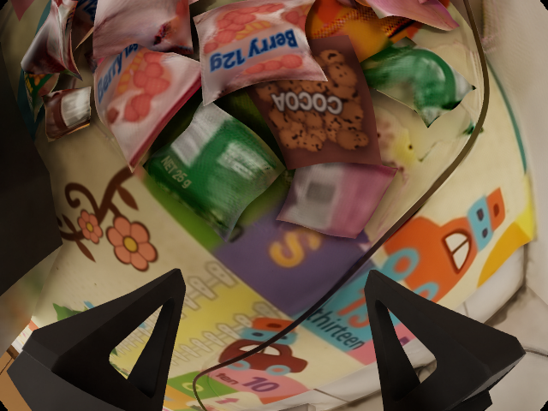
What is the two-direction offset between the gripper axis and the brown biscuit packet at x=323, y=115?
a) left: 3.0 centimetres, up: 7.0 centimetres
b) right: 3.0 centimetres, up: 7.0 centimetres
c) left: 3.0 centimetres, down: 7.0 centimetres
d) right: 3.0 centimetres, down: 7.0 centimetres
b
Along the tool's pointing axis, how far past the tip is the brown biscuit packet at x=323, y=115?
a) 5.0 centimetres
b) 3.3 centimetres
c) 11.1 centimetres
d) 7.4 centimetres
d
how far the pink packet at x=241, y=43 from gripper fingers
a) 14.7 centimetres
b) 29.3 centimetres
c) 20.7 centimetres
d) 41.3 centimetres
a
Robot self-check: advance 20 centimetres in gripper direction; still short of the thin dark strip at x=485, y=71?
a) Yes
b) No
b
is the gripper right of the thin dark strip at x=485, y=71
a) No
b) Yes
a
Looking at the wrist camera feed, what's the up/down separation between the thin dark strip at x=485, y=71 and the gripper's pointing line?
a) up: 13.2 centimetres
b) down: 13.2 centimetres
a
